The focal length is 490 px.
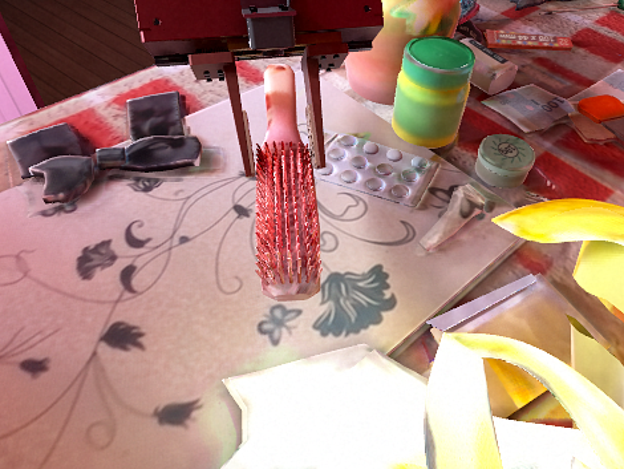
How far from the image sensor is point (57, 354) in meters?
0.32

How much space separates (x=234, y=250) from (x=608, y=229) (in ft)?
0.81

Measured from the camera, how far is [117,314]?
33.3cm

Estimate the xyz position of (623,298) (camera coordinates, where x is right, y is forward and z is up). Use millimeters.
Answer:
(167, 250, -34)

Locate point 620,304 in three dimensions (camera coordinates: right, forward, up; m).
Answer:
(0.166, 0.250, -0.038)

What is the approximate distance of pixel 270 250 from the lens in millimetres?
264

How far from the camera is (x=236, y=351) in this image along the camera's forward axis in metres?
0.32

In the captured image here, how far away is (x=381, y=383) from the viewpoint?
0.28m

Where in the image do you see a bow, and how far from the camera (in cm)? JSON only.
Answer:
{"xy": [150, 144], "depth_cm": 42.7}

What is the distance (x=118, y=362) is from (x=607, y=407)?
0.872ft

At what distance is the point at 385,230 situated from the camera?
379mm

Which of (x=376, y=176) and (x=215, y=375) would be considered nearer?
(x=215, y=375)

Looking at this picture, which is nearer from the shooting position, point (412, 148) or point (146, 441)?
point (146, 441)

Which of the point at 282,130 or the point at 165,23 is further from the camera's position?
the point at 282,130

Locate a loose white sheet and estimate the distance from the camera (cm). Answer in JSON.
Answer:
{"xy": [299, 444], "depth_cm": 25.3}

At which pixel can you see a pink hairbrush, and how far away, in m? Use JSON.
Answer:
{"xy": [280, 173], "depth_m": 0.319}

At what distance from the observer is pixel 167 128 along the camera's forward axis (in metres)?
0.46

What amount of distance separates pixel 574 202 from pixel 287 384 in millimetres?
203

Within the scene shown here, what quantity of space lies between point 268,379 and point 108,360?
0.10m

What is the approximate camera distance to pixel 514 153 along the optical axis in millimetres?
408
